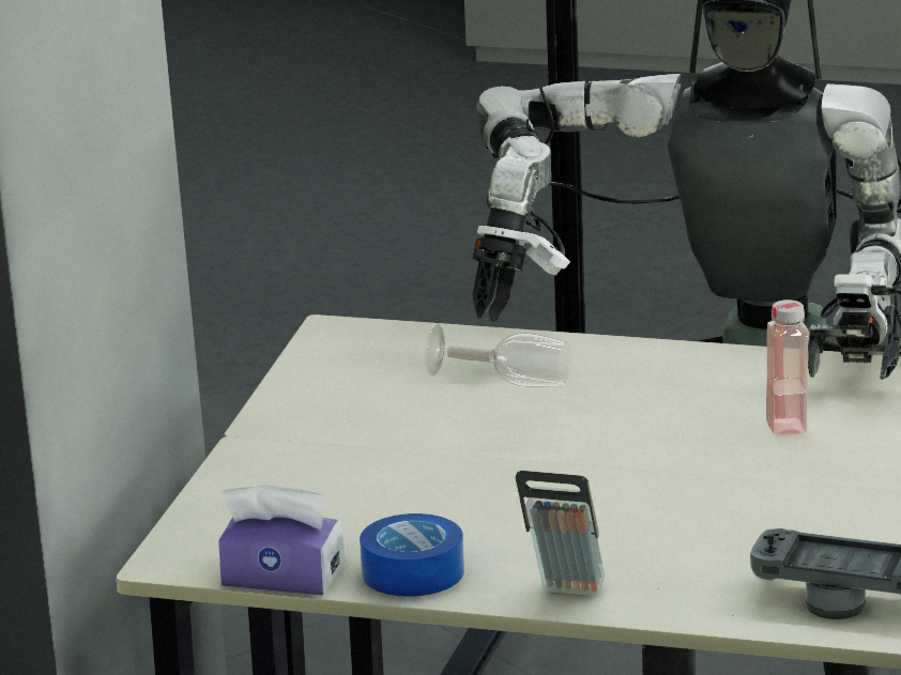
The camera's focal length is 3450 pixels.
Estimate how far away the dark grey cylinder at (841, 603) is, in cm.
379.5
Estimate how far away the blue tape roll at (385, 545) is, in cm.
395.2
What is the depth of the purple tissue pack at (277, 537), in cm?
407.2
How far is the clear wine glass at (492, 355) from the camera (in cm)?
444.9
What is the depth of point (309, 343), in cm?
462.0
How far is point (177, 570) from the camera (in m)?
4.027
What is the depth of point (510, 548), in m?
4.036
